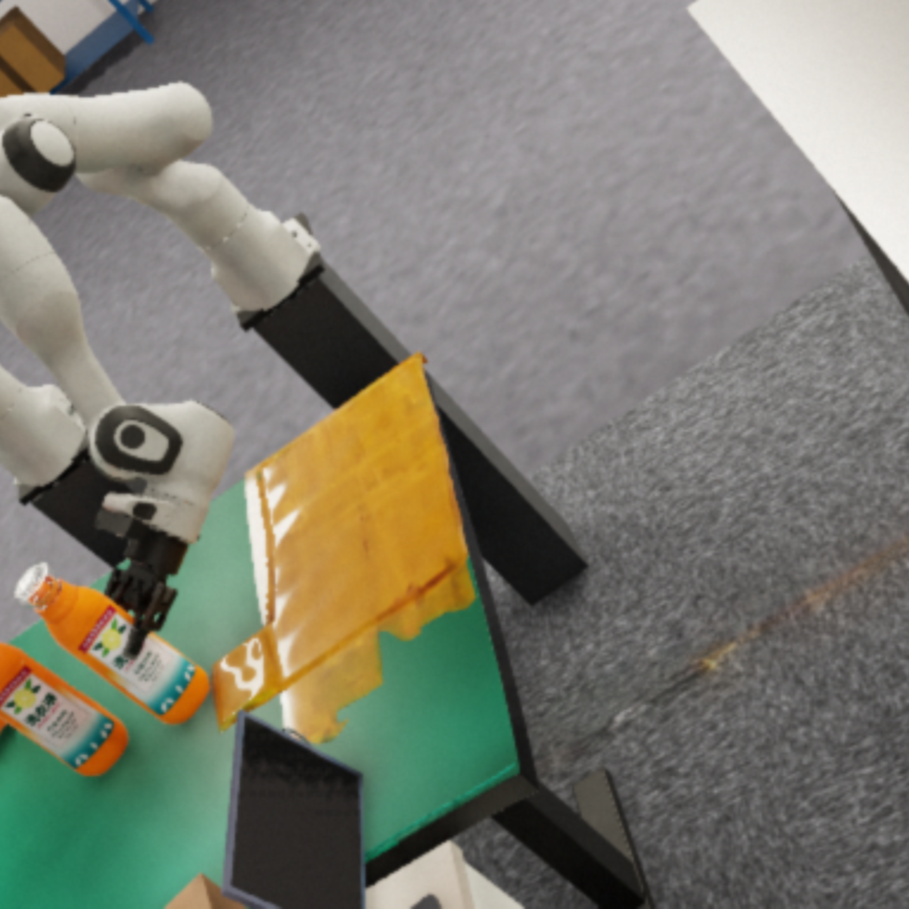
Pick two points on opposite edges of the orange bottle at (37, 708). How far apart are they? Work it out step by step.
Actual size ≈ 8.6 cm
Opposite edges: (21, 732), (59, 678)
Size in the image = sqrt((59 - 21)^2 + (732 - 678)^2) = 66 px
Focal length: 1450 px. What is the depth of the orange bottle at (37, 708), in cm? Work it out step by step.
Depth = focal length * actual size / size in the image = 1450 * 8.6 / 66 = 188.9 cm
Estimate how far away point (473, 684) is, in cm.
167.8
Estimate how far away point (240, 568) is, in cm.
211.7
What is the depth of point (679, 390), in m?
3.01
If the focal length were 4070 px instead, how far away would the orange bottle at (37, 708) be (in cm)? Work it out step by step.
Depth = focal length * actual size / size in the image = 4070 * 8.6 / 66 = 530.3 cm
